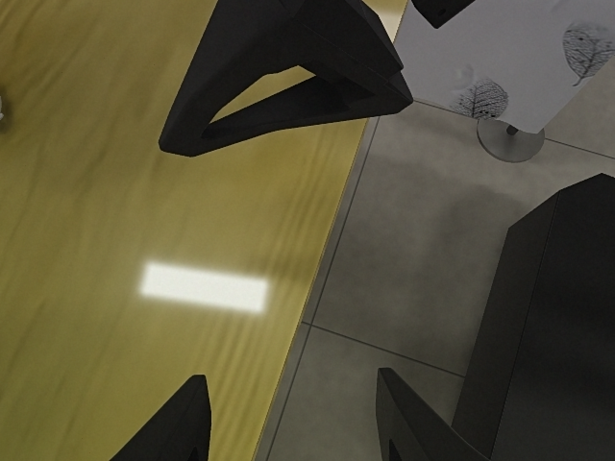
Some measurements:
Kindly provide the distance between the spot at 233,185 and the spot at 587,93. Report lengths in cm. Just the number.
120.2

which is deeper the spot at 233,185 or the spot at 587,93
spot at 587,93

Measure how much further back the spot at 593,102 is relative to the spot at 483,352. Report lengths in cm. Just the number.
29.1

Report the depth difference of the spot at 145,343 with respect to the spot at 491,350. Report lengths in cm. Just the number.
-58.9

